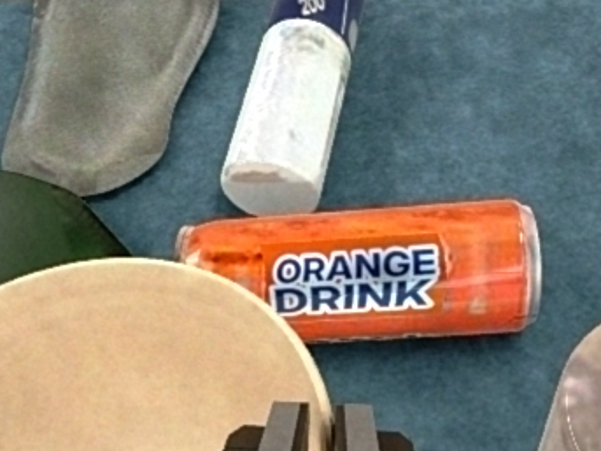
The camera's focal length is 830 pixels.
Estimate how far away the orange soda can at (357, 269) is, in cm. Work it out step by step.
True span ~ 5.4 cm
Endpoints: (353, 210), (362, 340)
Apparent span = sqrt((362 - 353)**2 + (340 - 210)**2) = 130 px
Distance = focal length * true span / apparent span = 830 * 5.4 / 130 = 34.5 cm
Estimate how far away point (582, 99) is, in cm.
43.2
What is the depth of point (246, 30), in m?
0.484
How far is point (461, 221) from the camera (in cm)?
33.4
